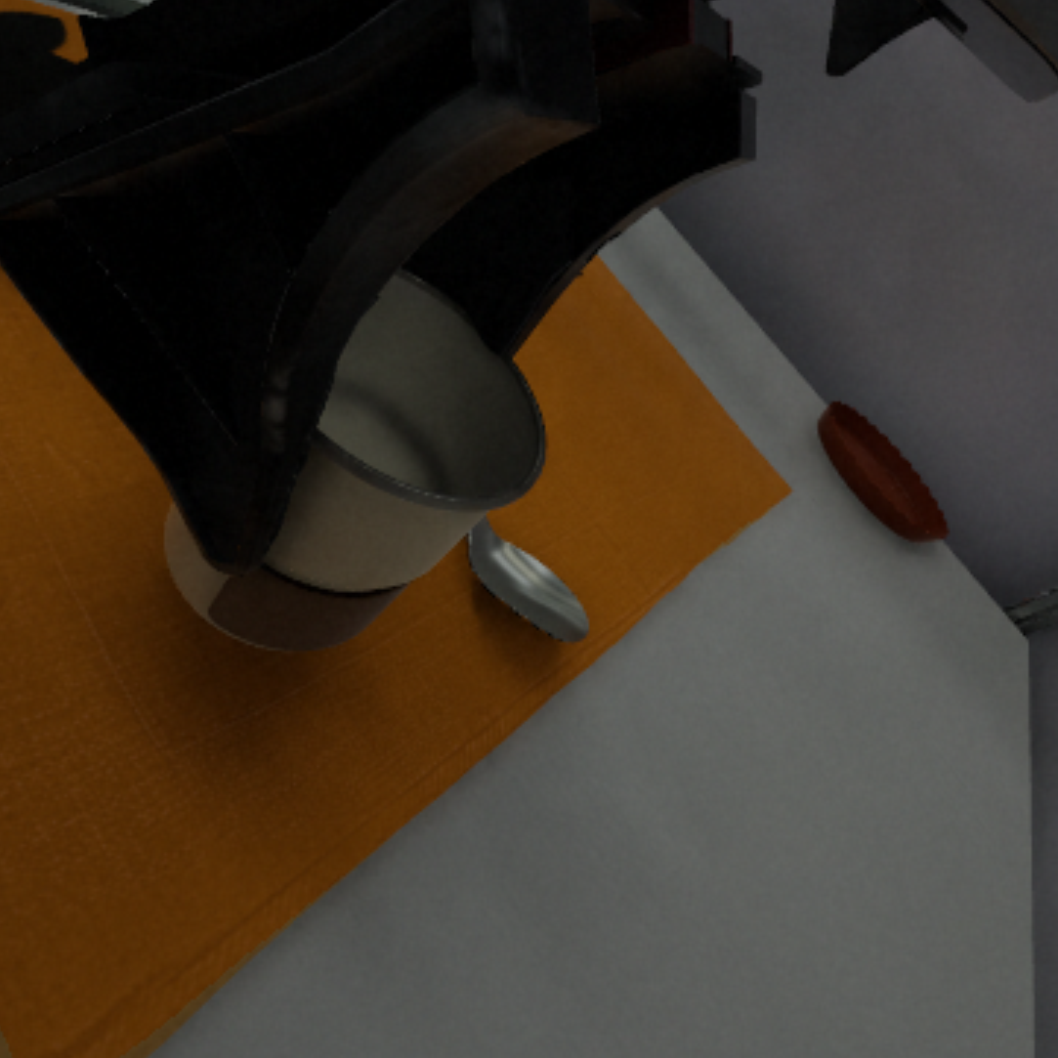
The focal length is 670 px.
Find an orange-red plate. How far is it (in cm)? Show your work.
Pixel: (874, 476)
Edges: (820, 416), (943, 538)
Size in the image = √((943 - 820)² + (538 - 416)²) = 173 px
Actual size ≈ 17.8 cm
Distance from the camera = focal length · actual size / size in the image = 670 · 17.8 / 173 = 68.9 cm
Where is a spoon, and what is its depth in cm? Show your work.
Pixel: (540, 587)
Edges: (469, 540), (585, 636)
Size in the image = √((585 - 469)² + (636 - 540)²) = 151 px
Actual size ≈ 6.3 cm
Distance from the camera = focal length · actual size / size in the image = 670 · 6.3 / 151 = 28.0 cm
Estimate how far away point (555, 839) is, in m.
0.237
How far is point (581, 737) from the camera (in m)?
0.272
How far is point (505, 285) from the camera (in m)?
0.173
